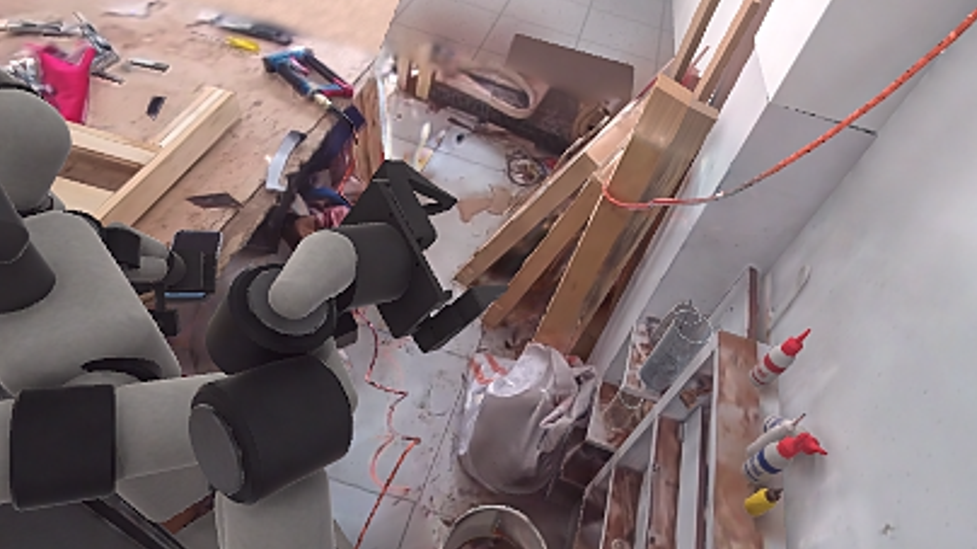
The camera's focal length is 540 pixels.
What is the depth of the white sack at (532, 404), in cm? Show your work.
Actual span ≈ 48.6 cm
Edge pixels: (532, 341), (532, 492)
Apparent span = 492 - 341 = 151 px
Distance = focal length · actual span / apparent span = 540 · 48.6 / 151 = 173.8 cm
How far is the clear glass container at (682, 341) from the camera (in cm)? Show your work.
Actual span ≈ 20.3 cm
Edge pixels: (650, 389), (701, 315)
Apparent span = √((701 - 650)² + (389 - 315)²) = 90 px
Distance = focal length · actual span / apparent span = 540 · 20.3 / 90 = 121.8 cm
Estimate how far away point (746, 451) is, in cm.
84.8
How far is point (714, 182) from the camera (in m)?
1.039
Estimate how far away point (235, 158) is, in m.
1.183
